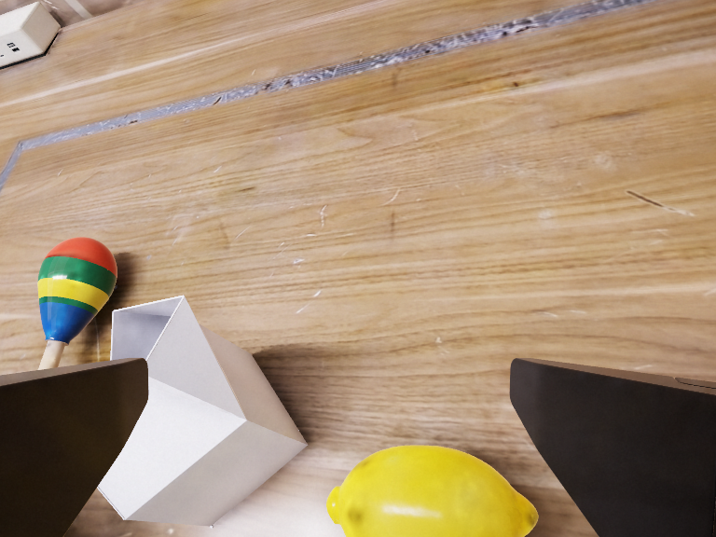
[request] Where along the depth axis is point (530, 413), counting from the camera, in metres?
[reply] 0.098
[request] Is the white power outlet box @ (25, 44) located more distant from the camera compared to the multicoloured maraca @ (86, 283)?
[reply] Yes.
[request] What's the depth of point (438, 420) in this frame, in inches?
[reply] 10.4
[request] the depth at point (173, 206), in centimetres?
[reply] 41.6
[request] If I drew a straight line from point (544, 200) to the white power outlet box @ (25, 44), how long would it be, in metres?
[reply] 0.773
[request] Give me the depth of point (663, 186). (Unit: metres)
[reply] 0.298
